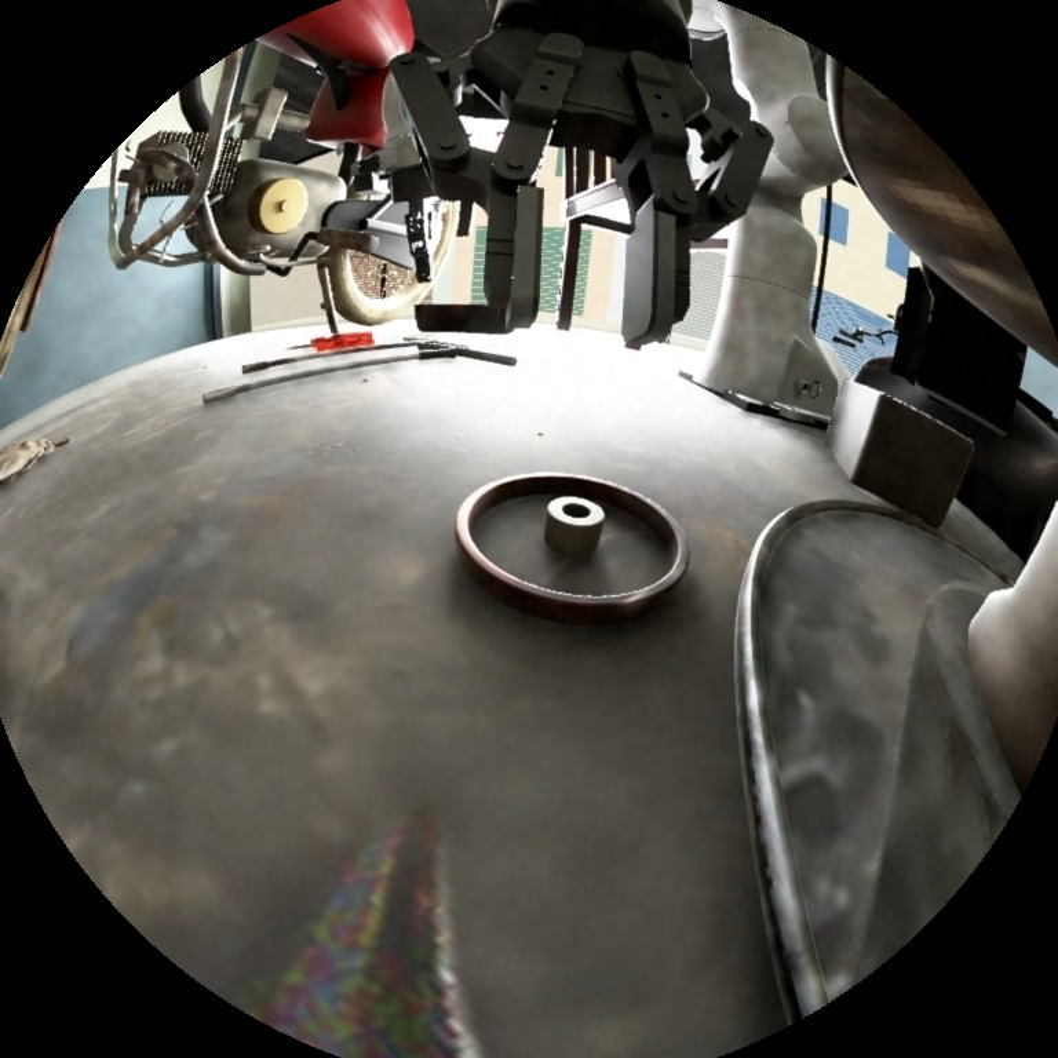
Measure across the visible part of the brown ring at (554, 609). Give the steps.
Physical span ≈ 6.4 cm
Edge pixels: (454, 530), (687, 569)
Apparent span = √((687 − 454)² + (569 − 530)²) = 236 px
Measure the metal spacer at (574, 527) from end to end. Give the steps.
Physical span ≈ 1.6 cm
Edge pixels: (545, 522), (601, 532)
Apparent span = √((601 − 545)² + (532 − 522)²) = 57 px
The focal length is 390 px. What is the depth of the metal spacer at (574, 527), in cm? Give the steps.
Depth = focal length × physical span ÷ apparent span = 390 × 1.6 ÷ 57 = 10.9 cm
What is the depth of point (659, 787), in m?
0.06
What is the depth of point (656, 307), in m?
0.08
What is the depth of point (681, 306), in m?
0.09
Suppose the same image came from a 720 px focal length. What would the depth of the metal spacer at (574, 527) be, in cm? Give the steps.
Depth = focal length × physical span ÷ apparent span = 720 × 1.6 ÷ 57 = 20.2 cm
